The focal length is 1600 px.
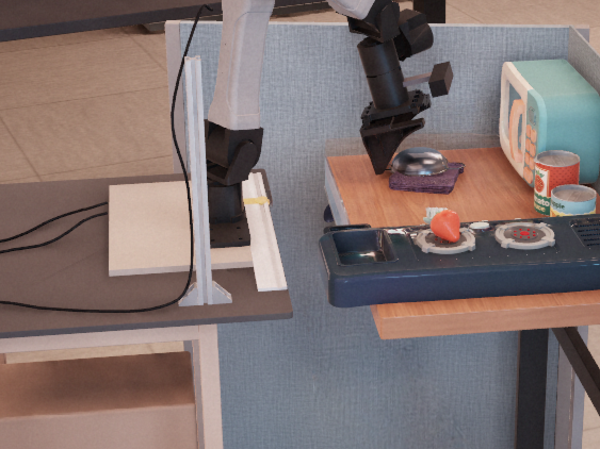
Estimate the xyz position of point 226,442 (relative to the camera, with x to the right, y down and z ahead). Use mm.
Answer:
(-138, 408, 2994)

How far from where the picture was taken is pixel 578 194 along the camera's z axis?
2336 millimetres

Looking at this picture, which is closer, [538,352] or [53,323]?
[53,323]

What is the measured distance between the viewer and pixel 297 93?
8.865 ft

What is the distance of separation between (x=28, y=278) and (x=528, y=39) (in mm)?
924

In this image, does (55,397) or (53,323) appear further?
(55,397)

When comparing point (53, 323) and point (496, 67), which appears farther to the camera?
point (496, 67)

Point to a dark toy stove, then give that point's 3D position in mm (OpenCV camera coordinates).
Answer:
[351, 252], at (72, 40, 2247)

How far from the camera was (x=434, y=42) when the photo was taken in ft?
8.66

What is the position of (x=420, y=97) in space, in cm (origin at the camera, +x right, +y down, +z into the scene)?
(19.0, -20.0, 251.9)

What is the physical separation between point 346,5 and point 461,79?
348 millimetres

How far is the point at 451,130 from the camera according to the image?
8.849 feet

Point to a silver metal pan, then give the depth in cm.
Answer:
(423, 158), 251.9 cm

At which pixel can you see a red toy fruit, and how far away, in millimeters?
[447, 223], 2180 millimeters

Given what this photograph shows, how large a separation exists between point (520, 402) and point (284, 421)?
44.5cm

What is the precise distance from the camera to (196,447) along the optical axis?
2.33 meters

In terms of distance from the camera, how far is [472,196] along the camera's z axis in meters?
2.46

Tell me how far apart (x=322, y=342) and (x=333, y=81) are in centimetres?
49.5

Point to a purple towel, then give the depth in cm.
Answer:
(446, 183), 248.2 cm

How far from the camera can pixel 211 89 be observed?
2718mm

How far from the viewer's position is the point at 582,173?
2.46 m
